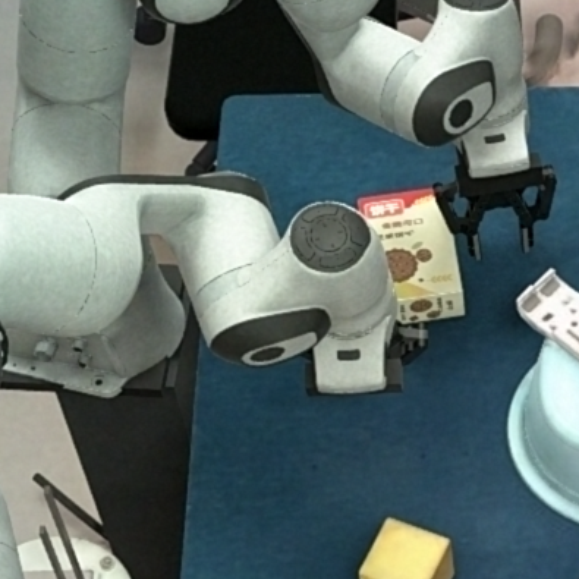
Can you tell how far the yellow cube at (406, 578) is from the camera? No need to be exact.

2.3 meters or so.

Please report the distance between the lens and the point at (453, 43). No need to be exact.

I'd estimate 2.4 meters.

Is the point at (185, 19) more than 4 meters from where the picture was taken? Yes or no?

No

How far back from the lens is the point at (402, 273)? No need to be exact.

Estimated at 2.6 meters.

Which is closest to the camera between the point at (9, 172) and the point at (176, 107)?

That's the point at (9, 172).

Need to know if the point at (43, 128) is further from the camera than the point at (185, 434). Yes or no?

No

